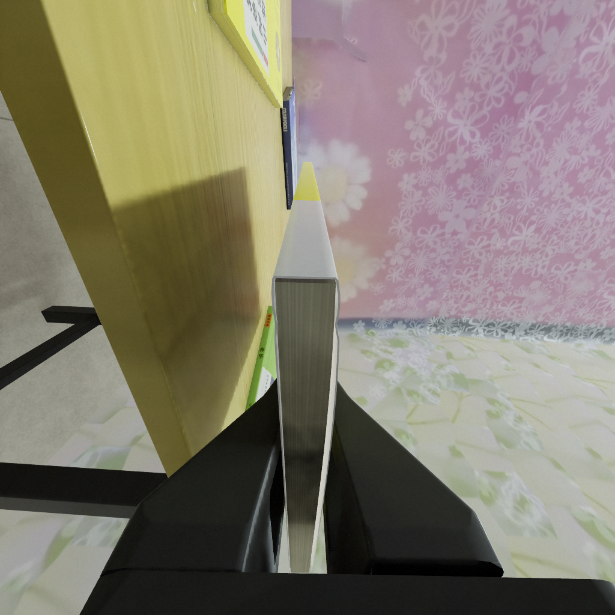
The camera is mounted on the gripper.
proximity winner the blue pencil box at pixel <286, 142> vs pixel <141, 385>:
Pixel <141, 385>
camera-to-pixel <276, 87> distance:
30.2 cm
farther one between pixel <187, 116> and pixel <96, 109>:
Pixel <187, 116>
